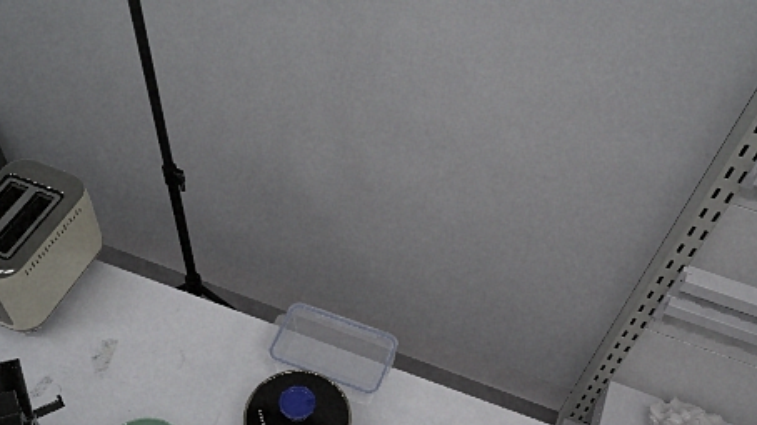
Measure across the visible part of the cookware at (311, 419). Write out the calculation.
Real size ≈ 16.2 cm
Endpoints: (243, 419), (351, 419)
Apparent size = 351 - 243 = 108 px
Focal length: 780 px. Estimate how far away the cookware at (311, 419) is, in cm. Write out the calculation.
Distance from the camera = focal length · real size / apparent size = 780 · 16.2 / 108 = 117.0 cm
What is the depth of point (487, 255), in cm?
175.4
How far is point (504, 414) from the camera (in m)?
1.31
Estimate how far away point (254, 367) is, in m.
1.32
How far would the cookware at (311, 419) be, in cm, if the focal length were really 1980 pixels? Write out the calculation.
Distance from the camera = focal length · real size / apparent size = 1980 · 16.2 / 108 = 297.0 cm
